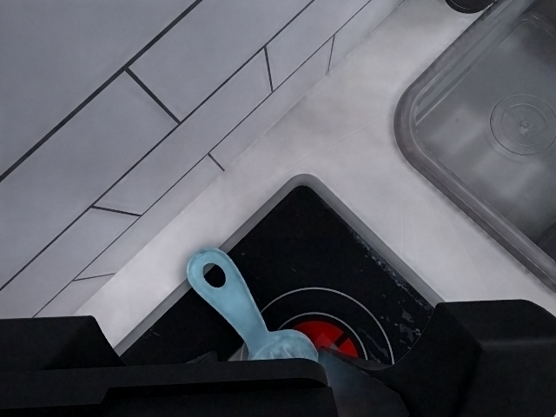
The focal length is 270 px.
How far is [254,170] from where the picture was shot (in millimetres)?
186

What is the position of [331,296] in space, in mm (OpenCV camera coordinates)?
(33, 54, 168)

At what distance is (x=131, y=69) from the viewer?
0.262 ft

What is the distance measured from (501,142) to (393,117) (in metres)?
0.133

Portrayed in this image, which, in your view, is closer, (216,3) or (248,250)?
(216,3)

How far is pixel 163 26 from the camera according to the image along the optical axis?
7.7 centimetres

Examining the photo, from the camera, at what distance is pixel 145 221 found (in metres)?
0.158

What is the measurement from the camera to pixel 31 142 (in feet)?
0.244

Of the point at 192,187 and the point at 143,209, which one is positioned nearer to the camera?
the point at 143,209

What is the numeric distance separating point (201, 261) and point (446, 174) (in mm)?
164

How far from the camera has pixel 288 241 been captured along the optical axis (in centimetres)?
17.4

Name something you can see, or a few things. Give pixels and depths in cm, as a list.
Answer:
- light blue utensil (248, 315): 16.2 cm

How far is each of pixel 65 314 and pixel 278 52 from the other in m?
0.199

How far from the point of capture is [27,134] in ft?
0.236

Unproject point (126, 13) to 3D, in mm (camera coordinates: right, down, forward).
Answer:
(-37, -48, 68)

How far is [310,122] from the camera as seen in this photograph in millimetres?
188

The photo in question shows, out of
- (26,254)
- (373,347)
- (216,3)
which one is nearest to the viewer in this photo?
(216,3)

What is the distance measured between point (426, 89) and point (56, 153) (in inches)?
7.97
